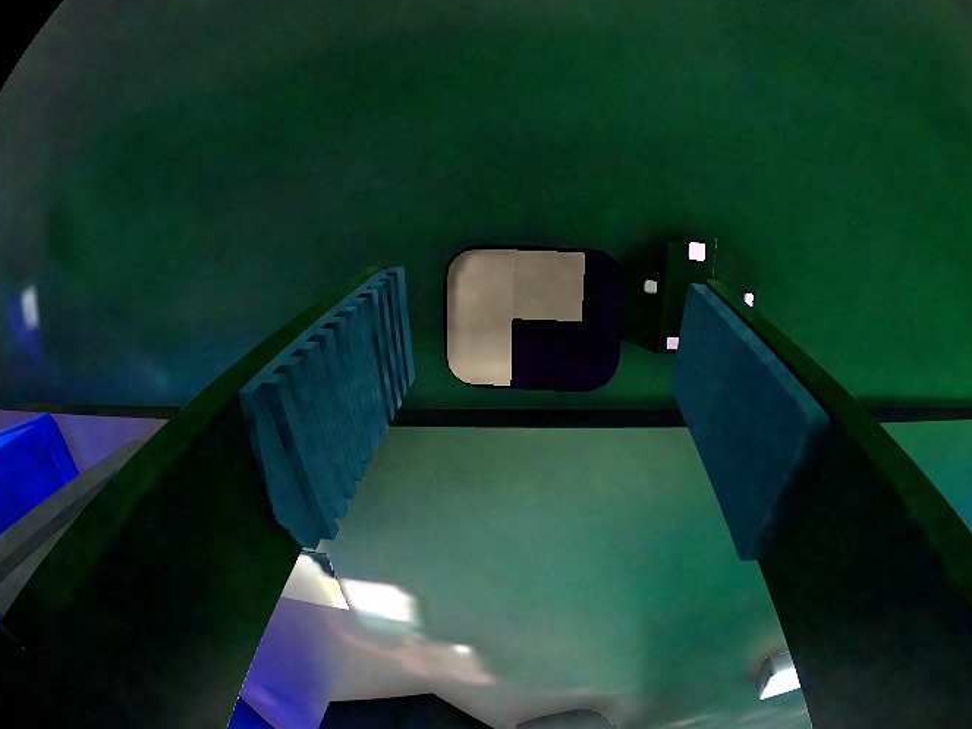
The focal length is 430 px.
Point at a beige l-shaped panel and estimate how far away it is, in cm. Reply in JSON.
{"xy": [546, 291], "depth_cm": 10.1}
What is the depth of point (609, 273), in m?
0.10
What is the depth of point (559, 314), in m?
0.10
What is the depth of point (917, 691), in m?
0.02
